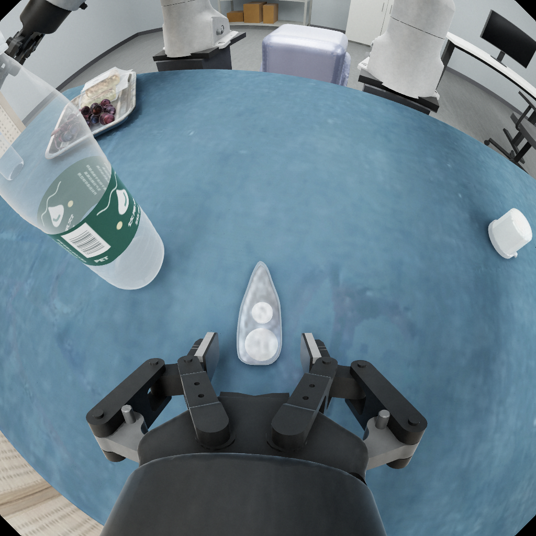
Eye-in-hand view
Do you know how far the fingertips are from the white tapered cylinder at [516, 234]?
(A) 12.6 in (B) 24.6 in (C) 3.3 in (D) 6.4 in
(A) 12.6 in
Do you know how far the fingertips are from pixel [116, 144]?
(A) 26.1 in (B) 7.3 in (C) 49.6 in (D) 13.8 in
(D) 13.8 in
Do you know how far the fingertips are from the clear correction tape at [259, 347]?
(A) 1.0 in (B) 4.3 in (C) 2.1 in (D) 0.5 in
(D) 0.5 in
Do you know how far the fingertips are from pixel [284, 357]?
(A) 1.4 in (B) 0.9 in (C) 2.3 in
(A) 1.4 in
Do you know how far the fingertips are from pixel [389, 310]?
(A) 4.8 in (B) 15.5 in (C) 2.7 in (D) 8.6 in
(A) 4.8 in
